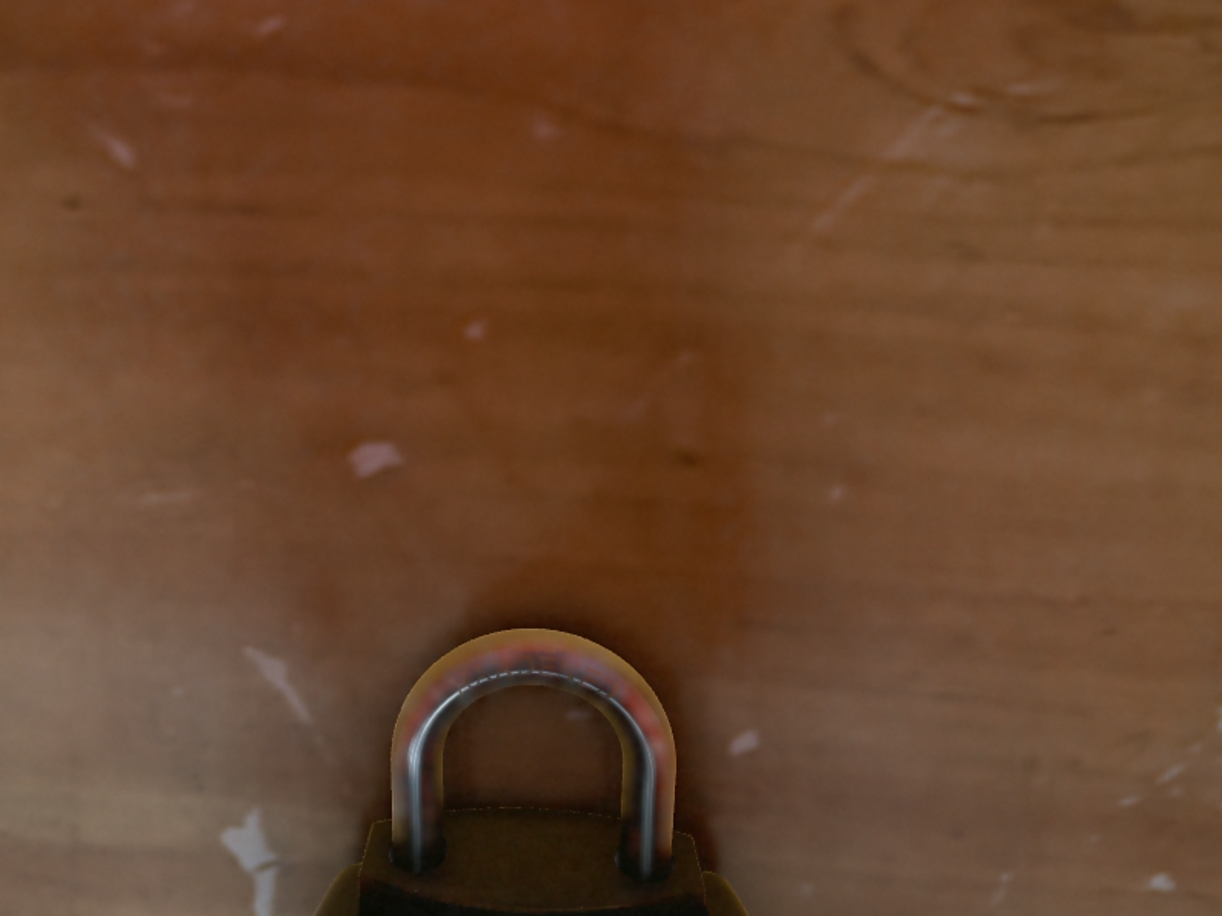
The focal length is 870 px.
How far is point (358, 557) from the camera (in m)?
0.09
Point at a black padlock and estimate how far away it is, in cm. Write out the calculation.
Pixel: (508, 852)
Opposite edges: (392, 789), (674, 789)
Apparent span = 674 - 392 = 282 px
True span ~ 2.6 cm
Depth = focal length * true span / apparent span = 870 * 2.6 / 282 = 8.0 cm
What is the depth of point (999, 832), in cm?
8.8
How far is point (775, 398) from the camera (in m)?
0.08
